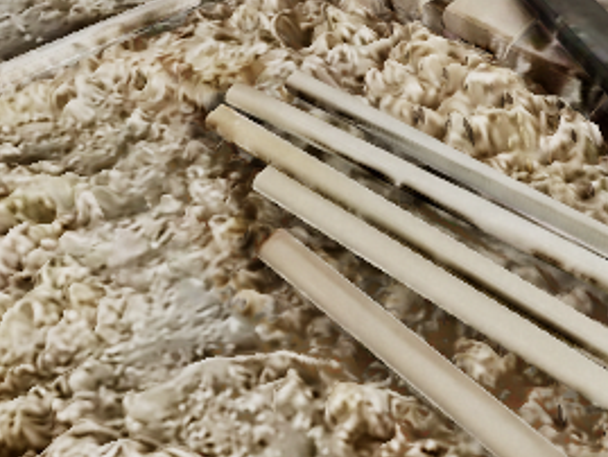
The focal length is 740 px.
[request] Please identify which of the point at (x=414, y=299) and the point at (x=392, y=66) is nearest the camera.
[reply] the point at (x=414, y=299)
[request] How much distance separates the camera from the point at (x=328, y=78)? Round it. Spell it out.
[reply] thirty centimetres
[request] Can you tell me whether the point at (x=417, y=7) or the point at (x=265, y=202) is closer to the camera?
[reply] the point at (x=265, y=202)
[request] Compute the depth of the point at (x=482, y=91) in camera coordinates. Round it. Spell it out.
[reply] thirty centimetres
